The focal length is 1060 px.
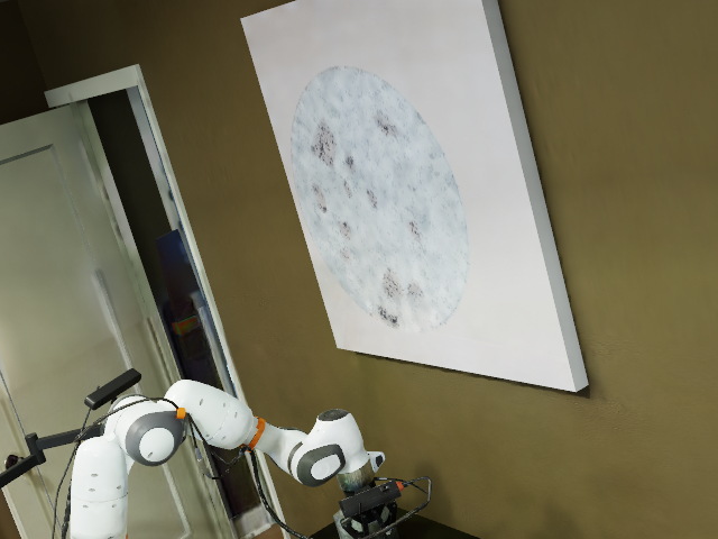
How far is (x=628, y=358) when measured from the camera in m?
2.08

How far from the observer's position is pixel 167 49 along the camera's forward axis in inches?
125.62

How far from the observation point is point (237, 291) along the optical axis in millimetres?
3404

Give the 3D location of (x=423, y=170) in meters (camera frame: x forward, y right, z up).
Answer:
(2.313, 0.141, 0.217)

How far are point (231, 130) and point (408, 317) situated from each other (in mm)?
859

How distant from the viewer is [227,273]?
3417 millimetres

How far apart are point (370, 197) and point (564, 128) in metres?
0.64

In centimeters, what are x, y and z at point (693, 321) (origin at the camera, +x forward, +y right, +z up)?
(190.8, 60.7, -9.4)

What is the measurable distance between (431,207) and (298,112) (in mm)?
499

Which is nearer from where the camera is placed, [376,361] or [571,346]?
[571,346]

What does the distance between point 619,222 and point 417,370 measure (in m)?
0.88

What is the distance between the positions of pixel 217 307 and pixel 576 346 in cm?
168.8

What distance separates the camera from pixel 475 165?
2.17m

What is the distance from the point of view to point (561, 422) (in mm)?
2316

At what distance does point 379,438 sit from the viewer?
117.99 inches

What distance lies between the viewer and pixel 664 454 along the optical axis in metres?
2.09

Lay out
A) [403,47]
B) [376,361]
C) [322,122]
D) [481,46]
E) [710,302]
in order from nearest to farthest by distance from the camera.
[710,302] → [481,46] → [403,47] → [322,122] → [376,361]

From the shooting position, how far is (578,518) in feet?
7.84

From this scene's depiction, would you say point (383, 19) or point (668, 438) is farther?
point (383, 19)

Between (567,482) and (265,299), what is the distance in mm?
1229

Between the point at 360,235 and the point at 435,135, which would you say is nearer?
the point at 435,135

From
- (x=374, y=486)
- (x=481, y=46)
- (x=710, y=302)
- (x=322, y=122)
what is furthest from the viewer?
(x=322, y=122)

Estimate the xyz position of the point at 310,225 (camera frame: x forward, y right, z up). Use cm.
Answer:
(278.9, -12.9, 11.7)
